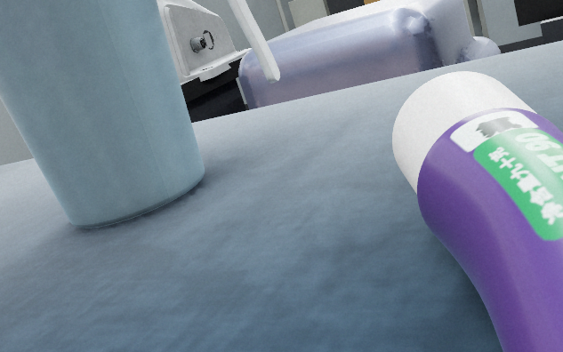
I need the actual distance from the point at x=117, y=24 to the light blue cup seen at x=119, y=73, not the on-screen one. Answer in inches. Answer: Around 0.7 inches
i need the depth for the light blue cup seen at x=119, y=73
Answer in inches. Answer: Around 9.0 inches
Quick one: depth of the point at x=531, y=136 in inches? Answer: Around 3.7 inches
